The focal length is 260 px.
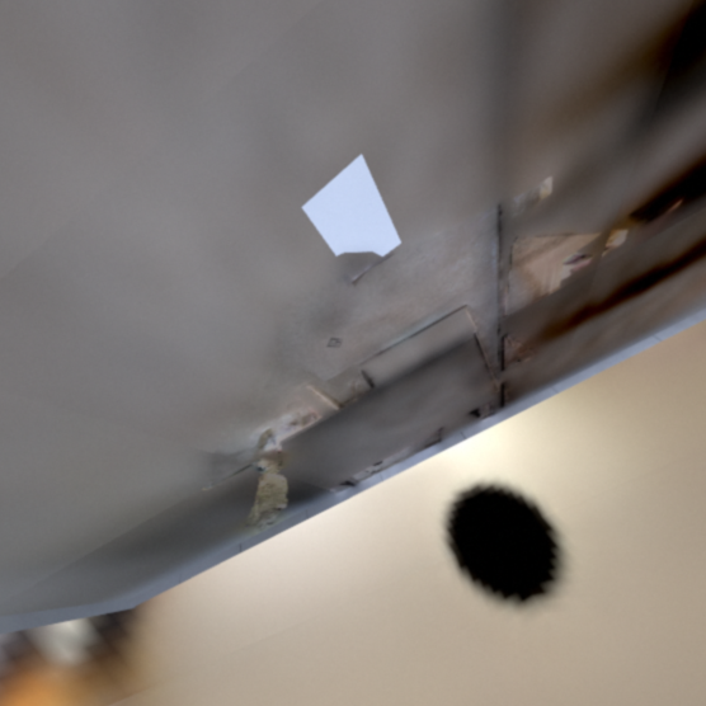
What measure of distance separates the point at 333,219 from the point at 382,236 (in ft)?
0.40

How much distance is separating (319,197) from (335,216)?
46 mm

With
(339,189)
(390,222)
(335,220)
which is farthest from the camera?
(390,222)

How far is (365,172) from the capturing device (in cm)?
49.1

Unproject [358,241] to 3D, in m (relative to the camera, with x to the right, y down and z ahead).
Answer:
(0.012, -0.254, 0.579)

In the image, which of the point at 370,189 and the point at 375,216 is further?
the point at 375,216

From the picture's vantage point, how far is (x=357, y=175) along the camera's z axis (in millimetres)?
491

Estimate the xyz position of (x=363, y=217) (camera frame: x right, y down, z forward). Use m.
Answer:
(0.022, -0.288, 0.546)

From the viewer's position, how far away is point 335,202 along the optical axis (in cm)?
51.0

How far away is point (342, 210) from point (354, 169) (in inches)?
2.68

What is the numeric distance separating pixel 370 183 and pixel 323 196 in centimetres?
9.3

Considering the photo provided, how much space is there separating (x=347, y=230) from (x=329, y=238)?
4.0 centimetres

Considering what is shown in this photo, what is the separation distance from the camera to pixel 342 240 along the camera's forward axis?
0.56m

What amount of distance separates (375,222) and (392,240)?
0.204 feet

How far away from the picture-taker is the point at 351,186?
49.9cm

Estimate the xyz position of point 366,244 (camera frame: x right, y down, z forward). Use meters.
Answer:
(0.030, -0.252, 0.588)

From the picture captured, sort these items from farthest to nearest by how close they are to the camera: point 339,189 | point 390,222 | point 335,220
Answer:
point 390,222 → point 335,220 → point 339,189

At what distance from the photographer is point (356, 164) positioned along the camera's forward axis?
47.9 cm

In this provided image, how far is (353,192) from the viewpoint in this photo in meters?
0.51

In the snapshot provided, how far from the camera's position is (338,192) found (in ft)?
1.64

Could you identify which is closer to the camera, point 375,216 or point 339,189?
point 339,189

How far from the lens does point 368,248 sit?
59.6 cm
